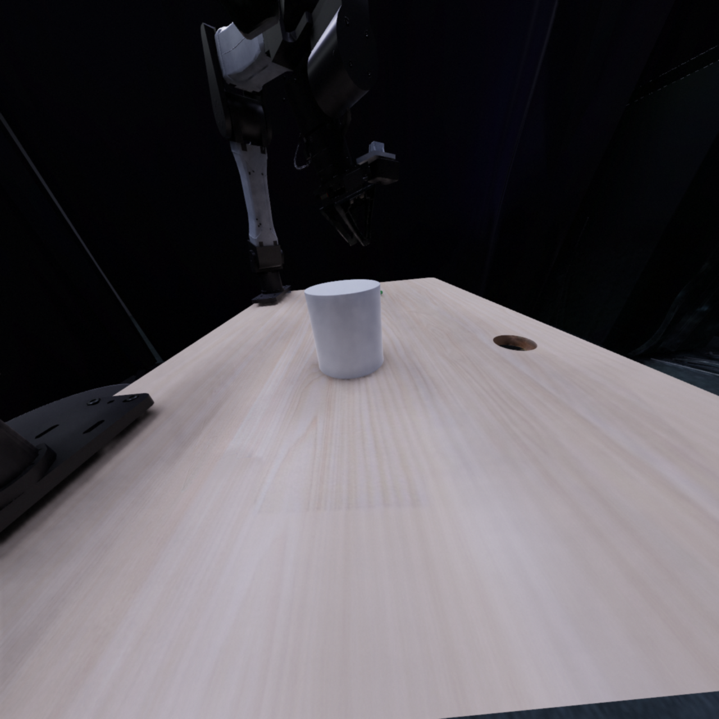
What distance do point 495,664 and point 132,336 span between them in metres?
2.178

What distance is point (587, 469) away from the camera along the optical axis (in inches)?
5.18

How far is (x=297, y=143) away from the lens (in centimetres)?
119.0

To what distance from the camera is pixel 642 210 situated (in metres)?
0.977

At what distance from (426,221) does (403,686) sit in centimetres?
171.2

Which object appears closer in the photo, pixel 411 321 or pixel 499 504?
pixel 499 504

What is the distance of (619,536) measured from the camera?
0.103m

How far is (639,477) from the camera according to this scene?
125 mm

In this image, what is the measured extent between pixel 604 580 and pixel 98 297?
85.14 inches

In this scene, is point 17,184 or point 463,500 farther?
point 17,184

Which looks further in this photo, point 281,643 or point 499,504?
point 499,504

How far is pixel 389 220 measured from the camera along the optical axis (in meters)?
1.372

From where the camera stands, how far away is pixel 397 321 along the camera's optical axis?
394 mm

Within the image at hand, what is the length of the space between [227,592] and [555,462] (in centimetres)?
19.9

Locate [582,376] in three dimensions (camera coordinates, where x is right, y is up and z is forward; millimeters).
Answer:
(225, -17, 210)

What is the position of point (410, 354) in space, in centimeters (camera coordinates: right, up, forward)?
(6.9, 0.7, 27.9)

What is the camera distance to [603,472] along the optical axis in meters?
0.129
